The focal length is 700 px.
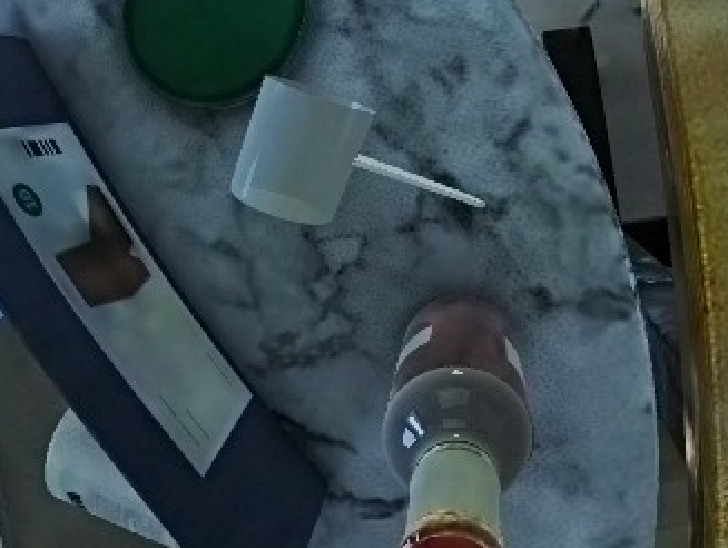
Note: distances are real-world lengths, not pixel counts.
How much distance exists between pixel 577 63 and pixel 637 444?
0.66 metres

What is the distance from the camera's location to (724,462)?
12.97 inches

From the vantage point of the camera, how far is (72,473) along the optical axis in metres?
0.29

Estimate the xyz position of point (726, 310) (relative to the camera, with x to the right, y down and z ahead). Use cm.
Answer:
(17.9, 1.6, 31.2)

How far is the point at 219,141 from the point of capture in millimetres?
301

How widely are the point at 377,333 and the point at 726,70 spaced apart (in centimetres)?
20.5

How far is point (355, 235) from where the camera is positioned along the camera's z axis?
11.88 inches

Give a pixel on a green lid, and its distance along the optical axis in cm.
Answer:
[212,47], 28.6 cm

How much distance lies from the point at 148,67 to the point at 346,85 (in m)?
0.09

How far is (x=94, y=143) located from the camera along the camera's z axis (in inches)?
12.20

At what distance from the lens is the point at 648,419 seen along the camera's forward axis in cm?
30.1

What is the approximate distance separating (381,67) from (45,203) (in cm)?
14.5

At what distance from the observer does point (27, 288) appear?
8.58 inches

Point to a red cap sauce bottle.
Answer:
(433, 417)

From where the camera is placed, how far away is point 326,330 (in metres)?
0.31

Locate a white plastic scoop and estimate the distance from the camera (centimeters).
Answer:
[301,161], 25.4 centimeters

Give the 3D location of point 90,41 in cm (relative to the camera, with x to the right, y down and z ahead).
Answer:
(-13.0, -10.9, 29.9)
